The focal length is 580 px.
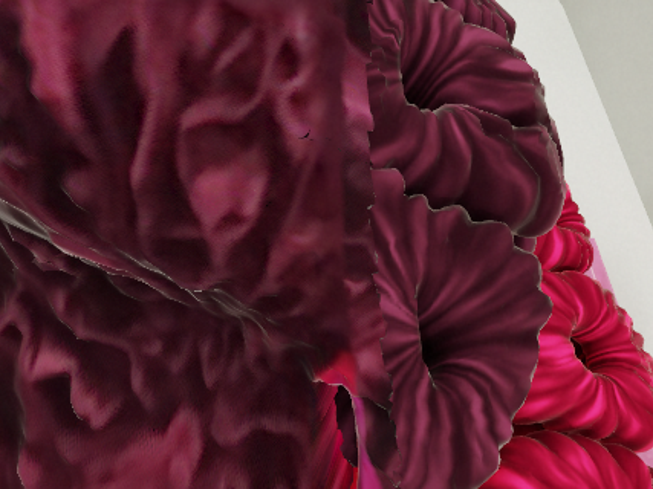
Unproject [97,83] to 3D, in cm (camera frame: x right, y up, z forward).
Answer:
(-5.9, 4.2, 14.9)

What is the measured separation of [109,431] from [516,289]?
127 millimetres

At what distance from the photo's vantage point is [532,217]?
0.666ft

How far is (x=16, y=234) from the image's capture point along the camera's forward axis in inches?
6.57

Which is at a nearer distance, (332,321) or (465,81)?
(332,321)

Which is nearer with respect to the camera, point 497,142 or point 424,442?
point 424,442

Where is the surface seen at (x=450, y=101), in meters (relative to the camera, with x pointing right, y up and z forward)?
(0.044, 0.051, 0.205)

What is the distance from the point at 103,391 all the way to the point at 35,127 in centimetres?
7.7

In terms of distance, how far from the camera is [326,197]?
0.522 ft

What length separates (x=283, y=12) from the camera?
18.0 centimetres

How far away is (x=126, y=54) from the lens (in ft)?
0.508

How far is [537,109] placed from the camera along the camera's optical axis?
20.9 cm

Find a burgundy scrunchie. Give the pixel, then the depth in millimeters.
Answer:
[398, 304], 160 millimeters

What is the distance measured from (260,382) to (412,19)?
134mm

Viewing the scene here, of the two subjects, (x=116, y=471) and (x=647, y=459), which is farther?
(x=647, y=459)

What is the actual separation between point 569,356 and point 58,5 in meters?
0.235

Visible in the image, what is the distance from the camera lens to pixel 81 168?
0.468 ft

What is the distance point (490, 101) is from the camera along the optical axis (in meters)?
0.204
